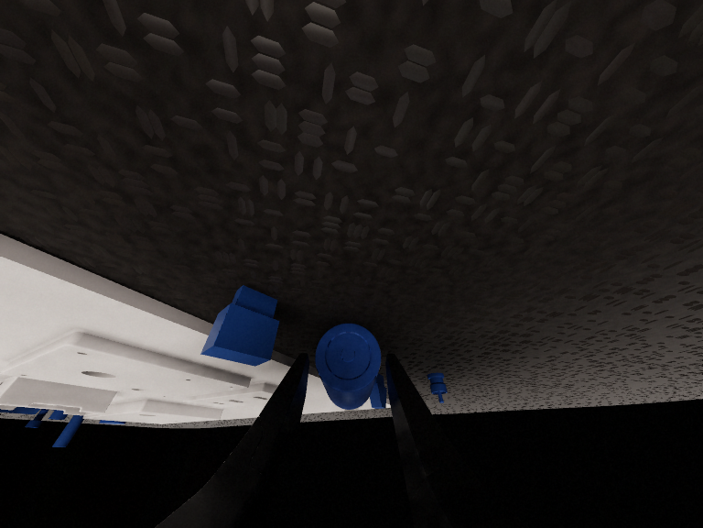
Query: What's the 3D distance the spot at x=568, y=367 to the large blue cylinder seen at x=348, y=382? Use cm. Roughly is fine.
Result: 20cm
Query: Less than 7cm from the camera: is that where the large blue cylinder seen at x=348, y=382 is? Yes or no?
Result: no
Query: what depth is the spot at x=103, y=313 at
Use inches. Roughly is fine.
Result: 4in
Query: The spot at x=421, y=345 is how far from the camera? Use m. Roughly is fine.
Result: 0.14m
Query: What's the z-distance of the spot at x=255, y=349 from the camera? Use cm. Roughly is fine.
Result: 8cm
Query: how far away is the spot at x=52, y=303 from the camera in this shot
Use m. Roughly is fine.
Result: 0.09m
